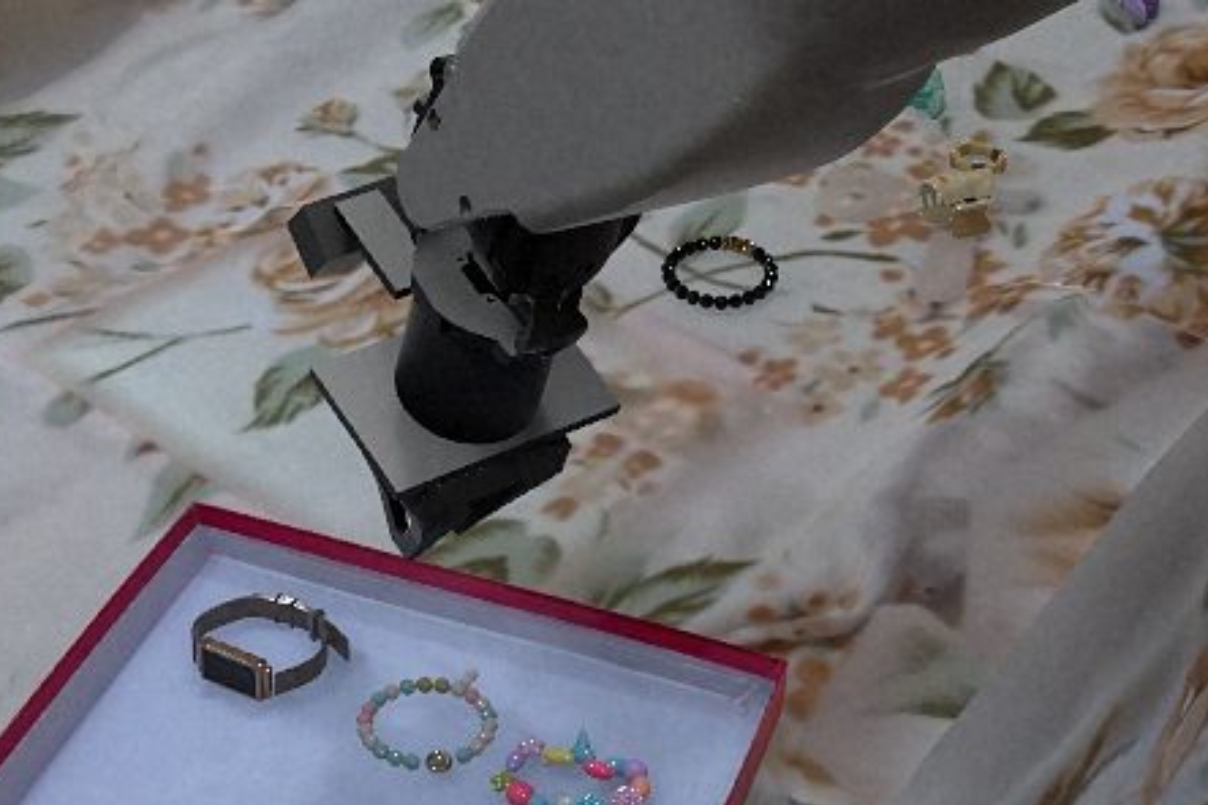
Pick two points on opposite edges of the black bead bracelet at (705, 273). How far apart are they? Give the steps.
True size ≈ 6.0 cm
Edges: (664, 273), (778, 273)
Apparent size = 778 - 664 = 114 px
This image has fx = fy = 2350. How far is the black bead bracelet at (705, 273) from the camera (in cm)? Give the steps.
Depth = focal length × true size / apparent size = 2350 × 6.0 / 114 = 123.7 cm
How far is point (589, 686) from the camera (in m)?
1.036
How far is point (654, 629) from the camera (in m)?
1.028
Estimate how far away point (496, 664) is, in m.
1.047
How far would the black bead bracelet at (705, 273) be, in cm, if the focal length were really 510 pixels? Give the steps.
Depth = focal length × true size / apparent size = 510 × 6.0 / 114 = 26.8 cm
